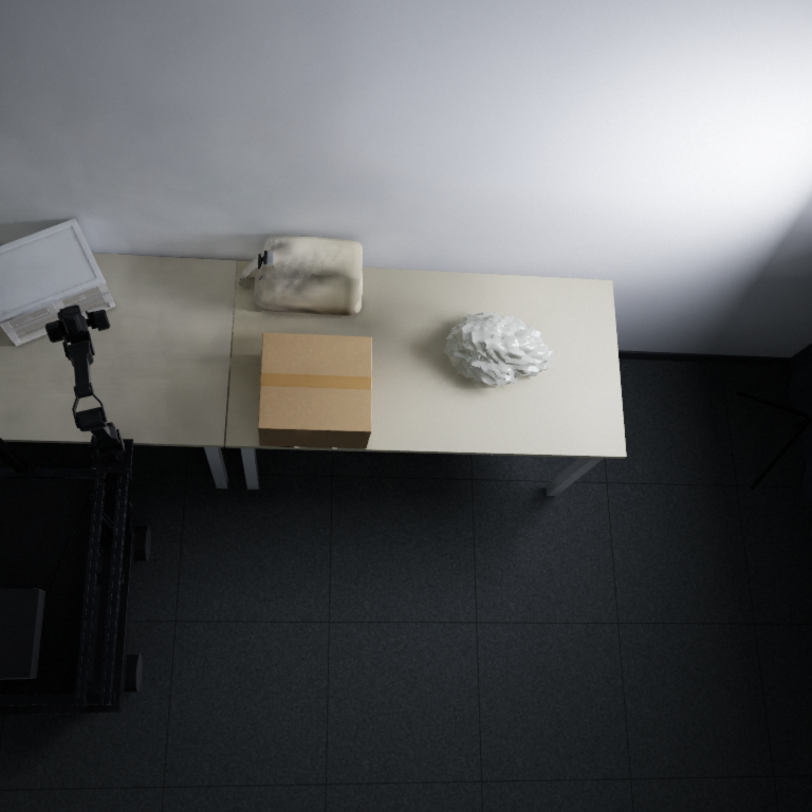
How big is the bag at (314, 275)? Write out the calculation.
Real size ≈ 42.8 cm
Edges: (242, 272), (362, 278)
Apparent size = sqrt((362 - 242)^2 + (278 - 272)^2) = 120 px
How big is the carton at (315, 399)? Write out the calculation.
Real size ≈ 37.2 cm
Edges: (314, 447), (317, 335)
Apparent size = sqrt((317 - 314)^2 + (447 - 335)^2) = 112 px
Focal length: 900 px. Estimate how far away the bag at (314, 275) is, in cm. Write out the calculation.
Depth = focal length * real size / apparent size = 900 * 42.8 / 120 = 321.0 cm
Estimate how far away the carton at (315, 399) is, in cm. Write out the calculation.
Depth = focal length * real size / apparent size = 900 * 37.2 / 112 = 298.9 cm
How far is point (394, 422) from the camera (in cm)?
310.4
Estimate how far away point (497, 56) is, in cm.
222.9
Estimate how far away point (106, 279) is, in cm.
313.7
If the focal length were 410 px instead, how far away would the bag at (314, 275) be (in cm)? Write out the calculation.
Depth = focal length * real size / apparent size = 410 * 42.8 / 120 = 146.2 cm
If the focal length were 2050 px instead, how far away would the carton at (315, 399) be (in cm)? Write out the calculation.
Depth = focal length * real size / apparent size = 2050 * 37.2 / 112 = 680.9 cm
